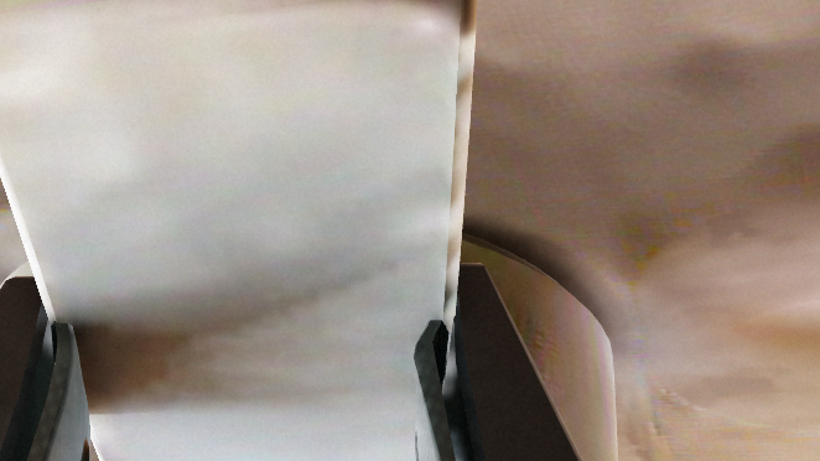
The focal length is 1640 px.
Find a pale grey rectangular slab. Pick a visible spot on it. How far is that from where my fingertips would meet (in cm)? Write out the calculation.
Where the fingertips would meet: at (262, 348), depth ≈ 12.4 cm
Pale grey rectangular slab: at (311, 193), depth ≈ 9.7 cm
Ahead = object depth - fingertip depth = 9.7 - 12.4 = -2.7 cm
Right of the fingertips ≈ 0.4 cm
Down from the fingertips ≈ -1.4 cm
Straight-line distance = √(ahead² + right² + down²) = √((-2.7)² + 0.4² + (-1.4)²) = 3.1 cm
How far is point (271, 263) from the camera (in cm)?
10.5
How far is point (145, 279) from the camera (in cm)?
10.7
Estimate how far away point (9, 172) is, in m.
0.096
